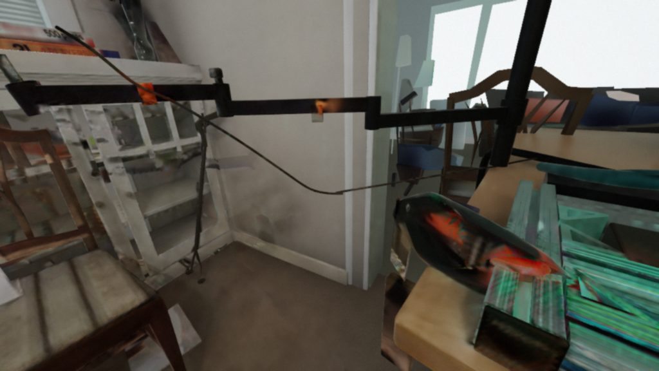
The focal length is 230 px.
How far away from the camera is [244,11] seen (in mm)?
985

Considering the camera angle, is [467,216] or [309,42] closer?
[467,216]

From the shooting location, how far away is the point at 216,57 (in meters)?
1.150

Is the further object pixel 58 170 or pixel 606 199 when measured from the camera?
pixel 58 170

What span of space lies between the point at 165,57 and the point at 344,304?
153.6 centimetres

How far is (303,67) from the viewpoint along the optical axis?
938 mm

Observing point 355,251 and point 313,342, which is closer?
point 313,342

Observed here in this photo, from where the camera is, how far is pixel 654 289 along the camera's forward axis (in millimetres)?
154

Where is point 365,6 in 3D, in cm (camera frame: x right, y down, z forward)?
(11.7, -57.6, 75.5)

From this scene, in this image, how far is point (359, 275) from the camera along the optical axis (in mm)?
1165

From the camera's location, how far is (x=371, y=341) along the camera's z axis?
933 millimetres

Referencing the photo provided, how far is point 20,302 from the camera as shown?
0.585 meters

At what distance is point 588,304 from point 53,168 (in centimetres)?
116.7

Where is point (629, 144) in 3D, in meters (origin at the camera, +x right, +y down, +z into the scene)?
(0.855, -0.116, 0.668)

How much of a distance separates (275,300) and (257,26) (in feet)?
4.039

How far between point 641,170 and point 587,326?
0.576 ft

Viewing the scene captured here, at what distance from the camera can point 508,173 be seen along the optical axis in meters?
0.473

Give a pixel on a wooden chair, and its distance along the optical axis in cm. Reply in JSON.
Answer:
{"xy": [38, 332], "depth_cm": 50.7}
